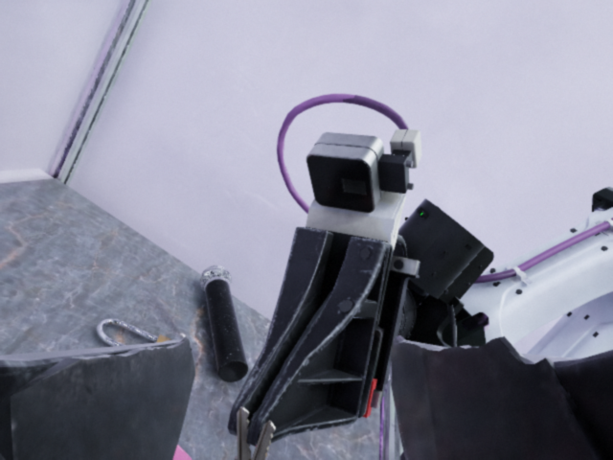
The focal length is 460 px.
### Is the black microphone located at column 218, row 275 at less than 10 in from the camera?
Nope

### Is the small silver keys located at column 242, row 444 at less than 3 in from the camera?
Nope

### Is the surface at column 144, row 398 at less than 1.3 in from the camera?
Nope

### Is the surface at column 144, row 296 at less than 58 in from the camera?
Yep

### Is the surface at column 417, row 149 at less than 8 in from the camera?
Nope

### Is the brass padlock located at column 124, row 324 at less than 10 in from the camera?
Nope

